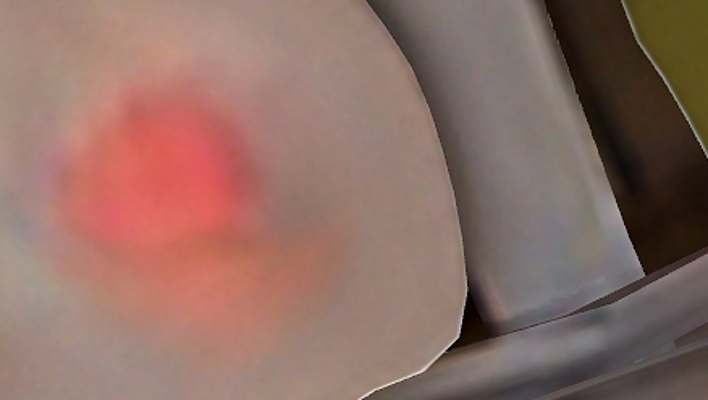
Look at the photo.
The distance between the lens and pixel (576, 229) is 210 millimetres.
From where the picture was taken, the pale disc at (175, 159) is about 207 millimetres away.
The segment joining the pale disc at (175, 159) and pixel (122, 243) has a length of 11 millimetres.
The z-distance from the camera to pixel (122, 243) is 210 millimetres.
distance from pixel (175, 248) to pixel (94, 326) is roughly 13 millimetres
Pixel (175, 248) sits 210 millimetres from the camera.
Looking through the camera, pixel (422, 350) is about 208 millimetres away.
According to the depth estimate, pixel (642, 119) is 217 millimetres from the camera.
